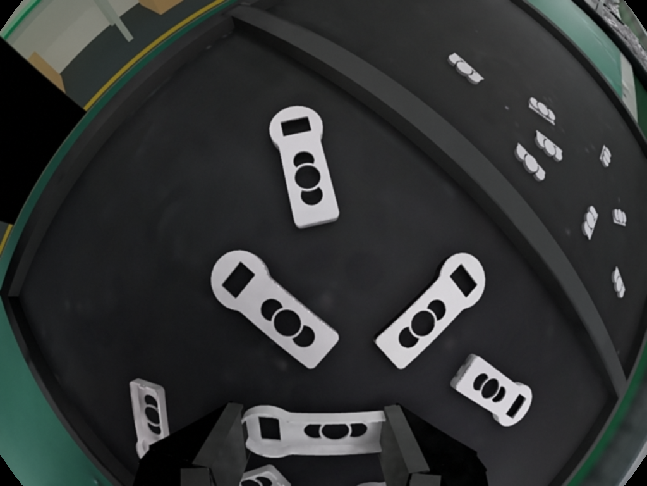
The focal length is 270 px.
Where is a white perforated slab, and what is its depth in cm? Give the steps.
Position in the image: (308, 212)
Opposite edges: (283, 170), (325, 161)
Size in the image = sqrt((325 - 283)**2 + (170 - 161)**2) = 43 px
Real size ~ 1.8 cm
Distance from the camera = focal length * real size / size in the image = 270 * 1.8 / 43 = 11.3 cm
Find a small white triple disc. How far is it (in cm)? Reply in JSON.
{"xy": [591, 210], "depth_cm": 11.4}
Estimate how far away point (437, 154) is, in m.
0.112
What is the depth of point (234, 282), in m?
0.108
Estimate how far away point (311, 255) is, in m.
0.110
